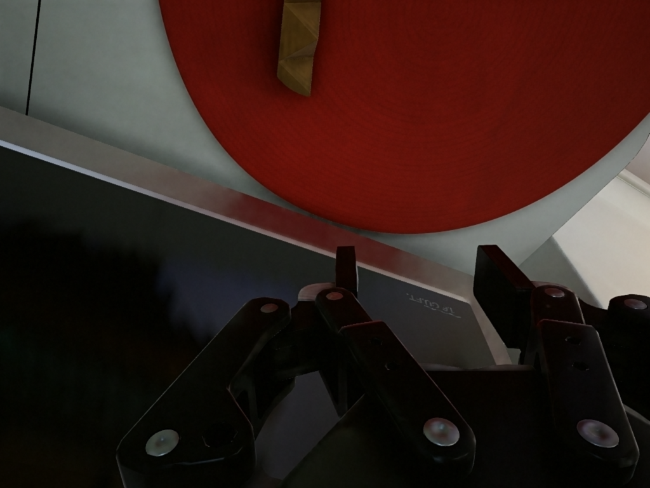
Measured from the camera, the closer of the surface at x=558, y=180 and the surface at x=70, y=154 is the surface at x=70, y=154.
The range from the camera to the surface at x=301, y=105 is thirty-three centimetres.
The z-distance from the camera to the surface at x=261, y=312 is twelve centimetres.
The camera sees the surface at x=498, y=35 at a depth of thirty centimetres.
